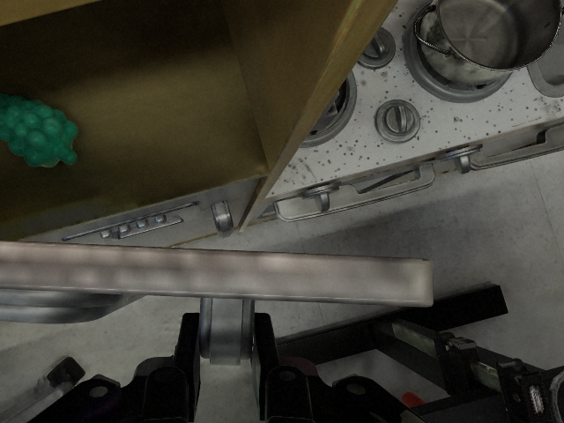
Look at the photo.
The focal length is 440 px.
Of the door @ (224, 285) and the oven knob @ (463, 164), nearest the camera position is the door.
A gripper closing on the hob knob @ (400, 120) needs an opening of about 35 millimetres.
